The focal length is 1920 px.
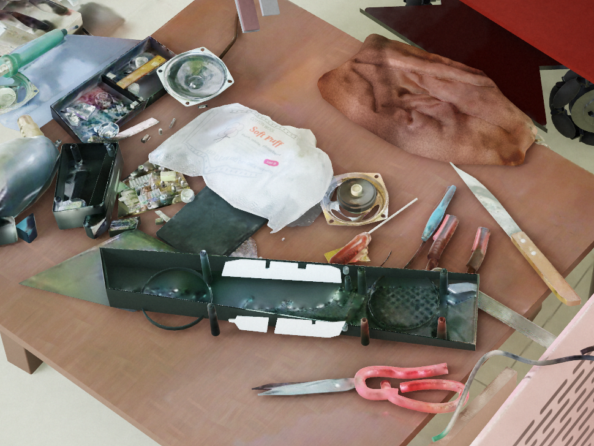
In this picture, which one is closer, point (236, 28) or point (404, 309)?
point (404, 309)

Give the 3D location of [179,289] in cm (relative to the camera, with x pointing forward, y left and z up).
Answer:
(223.8, 13.8, -7.8)

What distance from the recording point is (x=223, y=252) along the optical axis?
2278 mm

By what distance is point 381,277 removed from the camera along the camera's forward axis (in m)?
2.227

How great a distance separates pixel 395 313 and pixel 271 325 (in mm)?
143

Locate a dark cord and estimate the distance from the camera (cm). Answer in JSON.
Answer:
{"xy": [504, 354], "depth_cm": 207.1}

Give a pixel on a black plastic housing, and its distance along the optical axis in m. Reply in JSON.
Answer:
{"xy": [422, 309], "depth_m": 2.205}

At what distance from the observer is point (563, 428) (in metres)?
2.181

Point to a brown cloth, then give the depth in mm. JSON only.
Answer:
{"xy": [427, 124], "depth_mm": 2370}

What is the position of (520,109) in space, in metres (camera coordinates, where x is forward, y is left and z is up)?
(2.399, -0.279, 0.141)

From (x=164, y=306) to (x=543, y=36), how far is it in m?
0.568

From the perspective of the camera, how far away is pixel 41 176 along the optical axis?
231.0cm

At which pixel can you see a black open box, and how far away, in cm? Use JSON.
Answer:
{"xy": [85, 175], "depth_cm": 235.7}

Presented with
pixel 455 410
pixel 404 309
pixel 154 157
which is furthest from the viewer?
pixel 154 157

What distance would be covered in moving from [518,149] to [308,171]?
26.4 centimetres

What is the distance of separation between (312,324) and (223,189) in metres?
0.239

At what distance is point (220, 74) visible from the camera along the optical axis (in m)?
2.426

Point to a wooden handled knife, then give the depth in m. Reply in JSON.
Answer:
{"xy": [515, 234], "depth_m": 2.272}

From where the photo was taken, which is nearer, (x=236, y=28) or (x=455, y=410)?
(x=455, y=410)

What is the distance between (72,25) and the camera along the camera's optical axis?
2.693m

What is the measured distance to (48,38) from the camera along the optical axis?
2.487m

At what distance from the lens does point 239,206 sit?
90.74 inches
